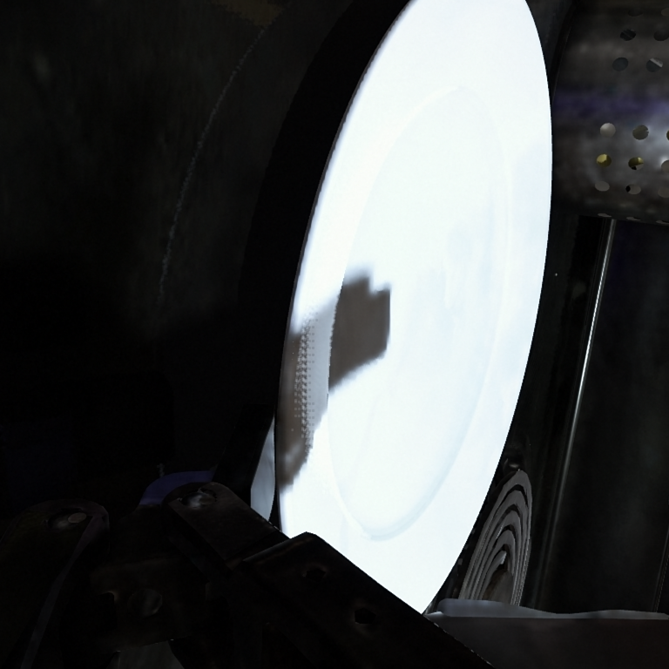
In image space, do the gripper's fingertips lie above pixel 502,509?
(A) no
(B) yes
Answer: B
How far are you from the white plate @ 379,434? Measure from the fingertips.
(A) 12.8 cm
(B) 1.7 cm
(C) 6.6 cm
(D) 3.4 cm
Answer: C
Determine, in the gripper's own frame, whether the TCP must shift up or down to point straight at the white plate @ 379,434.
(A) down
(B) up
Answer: A
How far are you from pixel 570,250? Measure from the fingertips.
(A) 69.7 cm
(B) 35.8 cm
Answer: B
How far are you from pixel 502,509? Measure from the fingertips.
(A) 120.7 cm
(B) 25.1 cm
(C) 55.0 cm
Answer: B
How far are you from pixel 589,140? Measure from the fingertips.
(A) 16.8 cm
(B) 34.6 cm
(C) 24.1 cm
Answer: C
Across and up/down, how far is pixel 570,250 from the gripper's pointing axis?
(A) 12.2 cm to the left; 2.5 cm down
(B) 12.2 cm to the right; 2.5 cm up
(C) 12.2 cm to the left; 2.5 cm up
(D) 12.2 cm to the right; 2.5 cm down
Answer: D
